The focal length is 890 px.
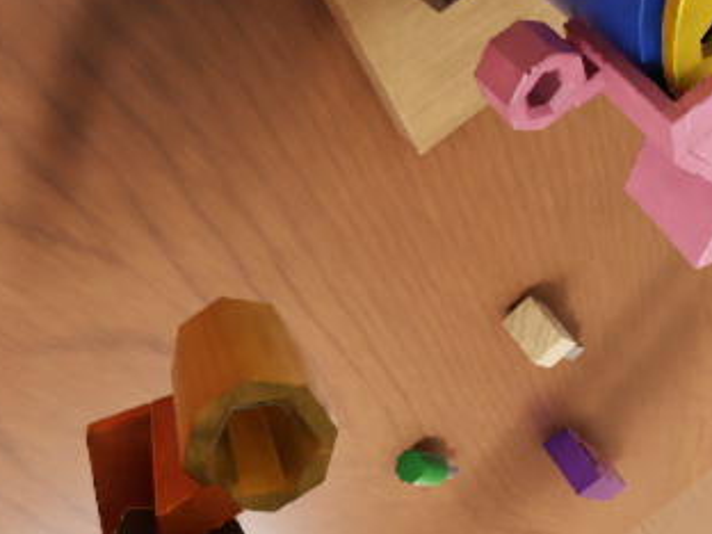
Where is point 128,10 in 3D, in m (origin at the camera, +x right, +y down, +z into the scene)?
(-0.040, -0.048, 0.155)

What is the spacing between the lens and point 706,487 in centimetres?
86.4

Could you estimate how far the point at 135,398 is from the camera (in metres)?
0.24

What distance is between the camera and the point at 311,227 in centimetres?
23.1

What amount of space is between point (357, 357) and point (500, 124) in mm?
94

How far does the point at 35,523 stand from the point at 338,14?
0.614 feet

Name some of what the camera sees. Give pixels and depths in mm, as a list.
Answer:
- wooden block peg (537, 343): 317 mm

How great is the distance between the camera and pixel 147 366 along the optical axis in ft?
0.77

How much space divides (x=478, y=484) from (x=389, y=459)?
0.366 feet

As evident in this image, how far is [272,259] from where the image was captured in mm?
231

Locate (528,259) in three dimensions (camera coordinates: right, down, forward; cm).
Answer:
(6.0, -0.3, 30.8)

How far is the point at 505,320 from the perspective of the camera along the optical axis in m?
0.32

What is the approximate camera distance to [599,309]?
0.38 meters

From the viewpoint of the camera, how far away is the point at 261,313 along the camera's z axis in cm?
9.6
